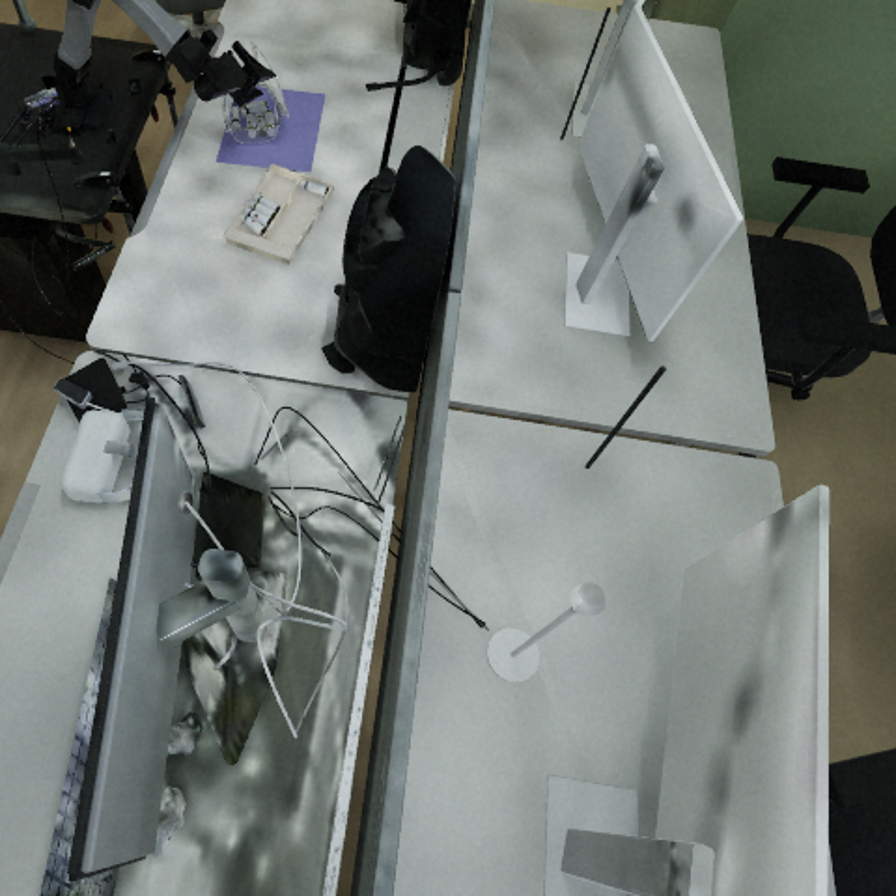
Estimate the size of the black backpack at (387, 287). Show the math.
Actual size ≈ 47.4 cm
Edge pixels: (369, 376), (416, 145)
Size in the image = √((416 - 369)² + (376 - 145)²) = 236 px
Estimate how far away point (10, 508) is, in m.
2.155
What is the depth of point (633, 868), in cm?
90.8
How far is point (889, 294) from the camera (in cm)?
194.7
